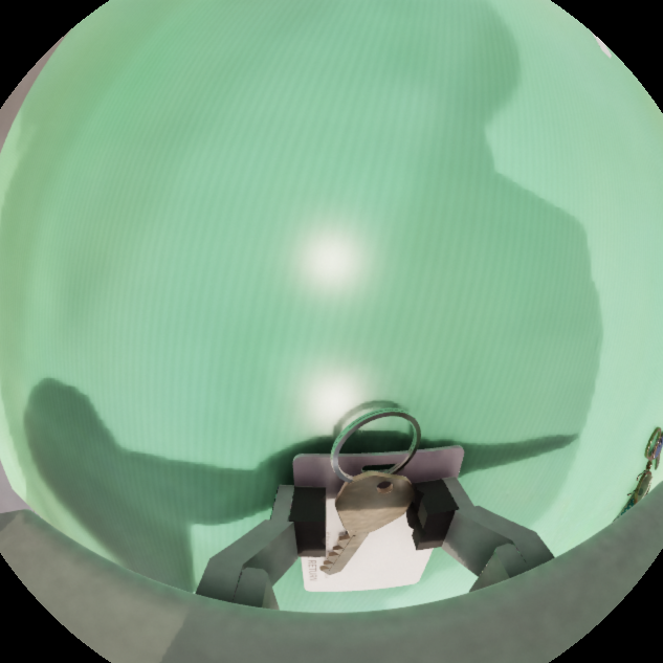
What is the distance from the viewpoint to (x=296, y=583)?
0.090 m

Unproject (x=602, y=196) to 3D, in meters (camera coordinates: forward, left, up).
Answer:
(0.065, -0.117, 0.058)

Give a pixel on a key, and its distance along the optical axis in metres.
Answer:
(371, 516), 0.073 metres

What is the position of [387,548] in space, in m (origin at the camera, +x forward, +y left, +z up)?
(0.081, -0.022, -0.084)

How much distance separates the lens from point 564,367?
7.5 centimetres

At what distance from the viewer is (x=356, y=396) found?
0.246ft

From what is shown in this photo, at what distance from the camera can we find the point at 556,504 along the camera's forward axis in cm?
8.7

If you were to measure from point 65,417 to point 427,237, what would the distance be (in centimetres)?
15.8

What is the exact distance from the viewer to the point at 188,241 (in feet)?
0.223

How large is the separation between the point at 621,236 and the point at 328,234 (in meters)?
0.133

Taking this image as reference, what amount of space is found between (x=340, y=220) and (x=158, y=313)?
5.9 centimetres

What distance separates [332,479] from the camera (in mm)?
75

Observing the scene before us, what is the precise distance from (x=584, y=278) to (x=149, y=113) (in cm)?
17.1

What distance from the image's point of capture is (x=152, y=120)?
0.198 ft

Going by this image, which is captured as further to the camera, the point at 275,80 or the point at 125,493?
the point at 125,493

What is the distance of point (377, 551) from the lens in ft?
0.267
